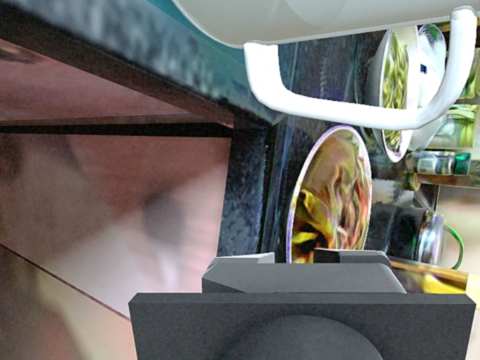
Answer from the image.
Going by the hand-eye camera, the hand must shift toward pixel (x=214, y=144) up.
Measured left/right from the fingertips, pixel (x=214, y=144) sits 3 inches left.
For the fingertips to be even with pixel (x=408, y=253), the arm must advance 13 inches.
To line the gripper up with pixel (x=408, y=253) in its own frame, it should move 8 inches right and 5 inches down.
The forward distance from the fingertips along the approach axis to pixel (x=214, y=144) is 4 inches.
